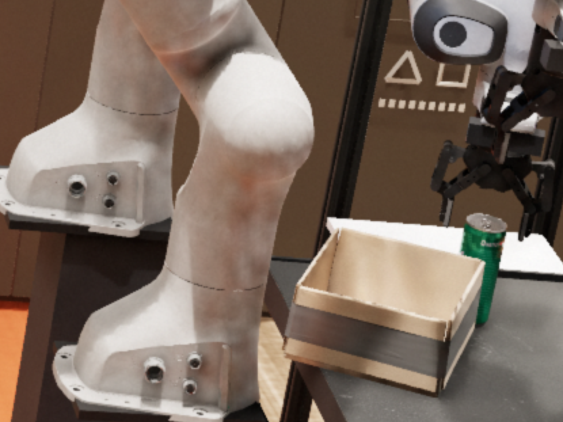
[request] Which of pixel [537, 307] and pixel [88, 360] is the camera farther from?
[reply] Pixel [537, 307]
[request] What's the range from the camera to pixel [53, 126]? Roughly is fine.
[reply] 14ft
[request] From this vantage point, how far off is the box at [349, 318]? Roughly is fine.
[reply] 13ft
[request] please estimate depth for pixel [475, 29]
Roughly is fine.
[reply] 13ft
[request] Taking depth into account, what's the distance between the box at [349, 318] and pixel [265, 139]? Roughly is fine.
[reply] 2ft
